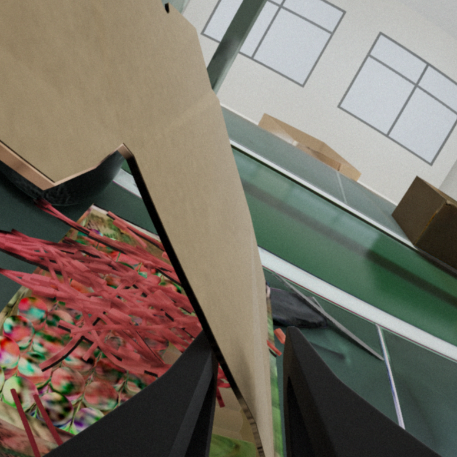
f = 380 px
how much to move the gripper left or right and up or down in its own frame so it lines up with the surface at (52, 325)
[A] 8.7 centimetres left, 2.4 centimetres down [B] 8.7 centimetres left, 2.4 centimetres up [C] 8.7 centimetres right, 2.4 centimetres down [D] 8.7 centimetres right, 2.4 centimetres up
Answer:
A
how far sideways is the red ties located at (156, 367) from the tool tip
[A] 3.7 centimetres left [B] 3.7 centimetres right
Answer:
A
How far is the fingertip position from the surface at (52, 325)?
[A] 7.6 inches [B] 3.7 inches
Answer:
B
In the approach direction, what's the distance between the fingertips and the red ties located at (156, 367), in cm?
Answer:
1.2 centimetres
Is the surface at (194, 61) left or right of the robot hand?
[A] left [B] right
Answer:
A
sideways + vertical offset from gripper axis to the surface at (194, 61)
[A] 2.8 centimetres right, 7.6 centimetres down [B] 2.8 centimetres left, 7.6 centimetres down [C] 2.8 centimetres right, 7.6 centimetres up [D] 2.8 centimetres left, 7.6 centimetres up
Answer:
D
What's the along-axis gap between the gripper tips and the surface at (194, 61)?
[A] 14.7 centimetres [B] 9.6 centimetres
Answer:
B
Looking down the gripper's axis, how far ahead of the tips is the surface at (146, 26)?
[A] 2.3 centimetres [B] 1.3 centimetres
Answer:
A
